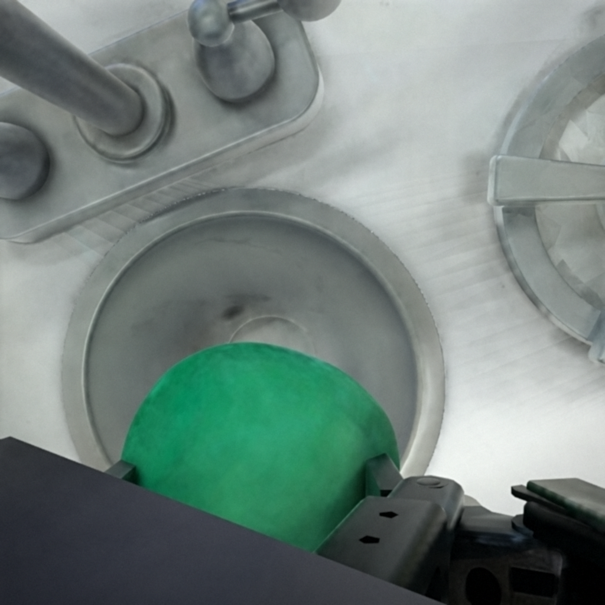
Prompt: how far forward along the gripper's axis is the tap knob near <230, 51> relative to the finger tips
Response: 5.3 cm

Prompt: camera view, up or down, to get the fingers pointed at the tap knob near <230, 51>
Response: up

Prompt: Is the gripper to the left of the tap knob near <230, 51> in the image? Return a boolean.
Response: false

